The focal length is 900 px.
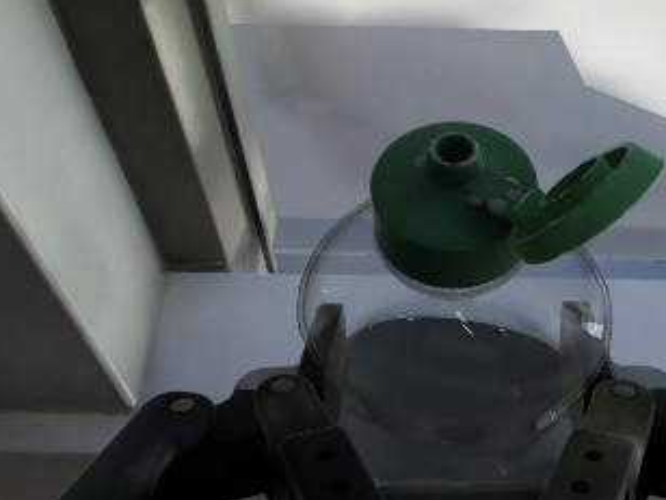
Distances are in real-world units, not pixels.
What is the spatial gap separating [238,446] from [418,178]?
62 mm

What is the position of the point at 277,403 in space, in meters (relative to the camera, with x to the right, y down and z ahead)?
(-0.010, 0.029, 0.173)

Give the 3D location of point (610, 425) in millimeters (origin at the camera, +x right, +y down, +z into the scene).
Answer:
(51, 32, 160)

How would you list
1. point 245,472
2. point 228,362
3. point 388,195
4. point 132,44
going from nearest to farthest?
point 388,195 < point 245,472 < point 132,44 < point 228,362

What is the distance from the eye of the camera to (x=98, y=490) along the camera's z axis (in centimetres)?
15.2

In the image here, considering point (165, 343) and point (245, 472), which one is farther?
point (165, 343)

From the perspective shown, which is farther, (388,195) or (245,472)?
(245,472)

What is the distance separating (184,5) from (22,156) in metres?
0.11

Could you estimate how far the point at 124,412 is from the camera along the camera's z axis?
1.438 feet

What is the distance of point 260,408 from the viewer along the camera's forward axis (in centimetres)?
17.4

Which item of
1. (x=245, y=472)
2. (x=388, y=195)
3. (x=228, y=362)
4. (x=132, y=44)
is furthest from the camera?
(x=228, y=362)

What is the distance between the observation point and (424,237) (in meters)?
0.15

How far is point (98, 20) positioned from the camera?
0.35 m

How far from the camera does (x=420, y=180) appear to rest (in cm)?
15.4

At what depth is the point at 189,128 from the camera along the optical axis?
1.342 ft

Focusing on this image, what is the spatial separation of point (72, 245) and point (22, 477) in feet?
0.50

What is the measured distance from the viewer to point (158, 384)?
448mm

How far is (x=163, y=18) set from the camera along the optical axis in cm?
37.0

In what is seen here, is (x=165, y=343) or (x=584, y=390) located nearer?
(x=584, y=390)

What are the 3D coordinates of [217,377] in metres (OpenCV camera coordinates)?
(-0.055, 0.062, 0.447)

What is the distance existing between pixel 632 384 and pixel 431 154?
64mm

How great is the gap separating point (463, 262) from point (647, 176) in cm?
3.9
